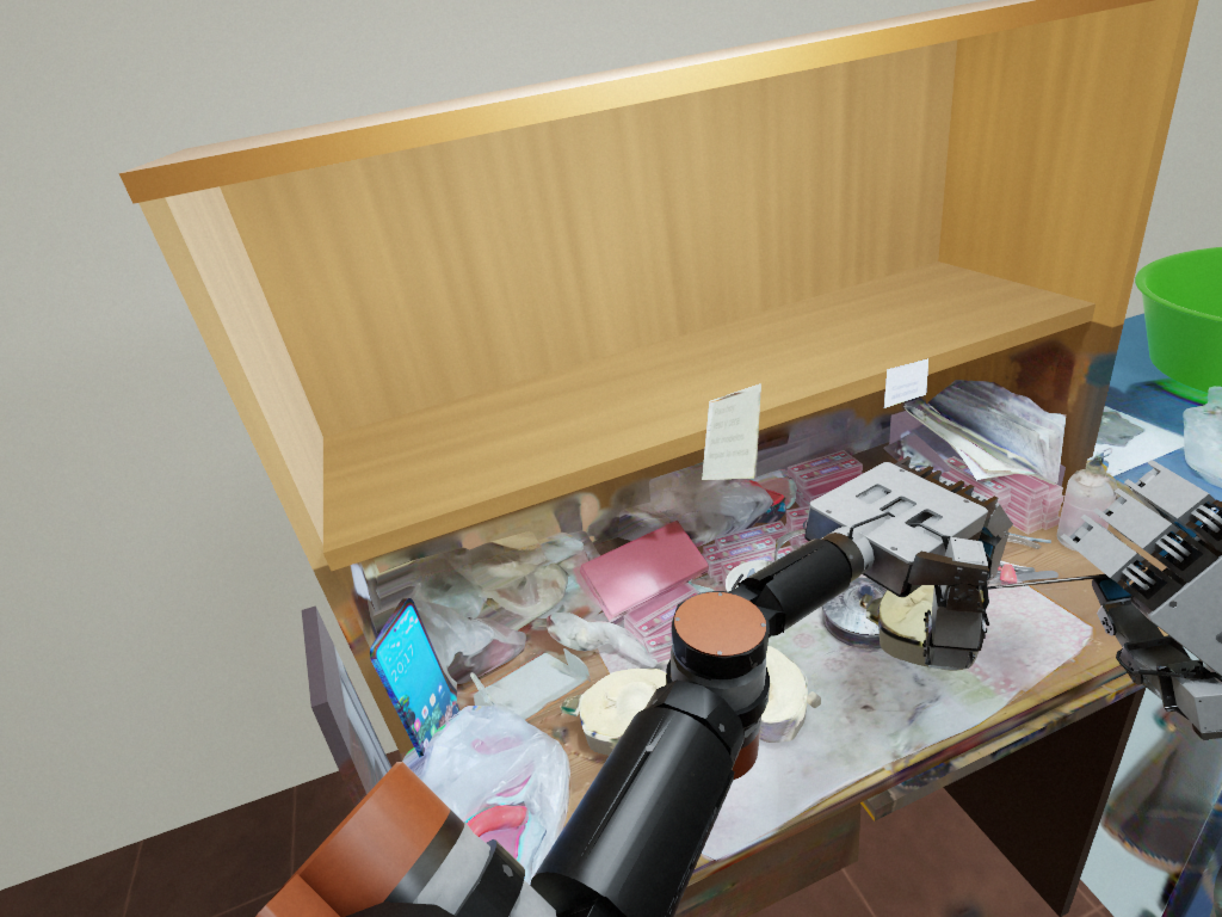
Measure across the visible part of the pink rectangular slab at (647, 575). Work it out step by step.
Physical size ≈ 7.8 cm
Endpoints: (630, 542), (658, 596)
Size in the image = sqrt((658 - 630)^2 + (596 - 542)^2) = 61 px
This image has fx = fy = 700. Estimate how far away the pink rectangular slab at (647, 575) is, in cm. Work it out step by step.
Depth = focal length * physical size / size in the image = 700 * 7.8 / 61 = 89.5 cm
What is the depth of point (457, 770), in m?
0.658
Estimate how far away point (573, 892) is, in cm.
36.9
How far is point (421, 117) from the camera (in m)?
0.473
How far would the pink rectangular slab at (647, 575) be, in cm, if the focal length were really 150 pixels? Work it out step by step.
Depth = focal length * physical size / size in the image = 150 * 7.8 / 61 = 19.2 cm
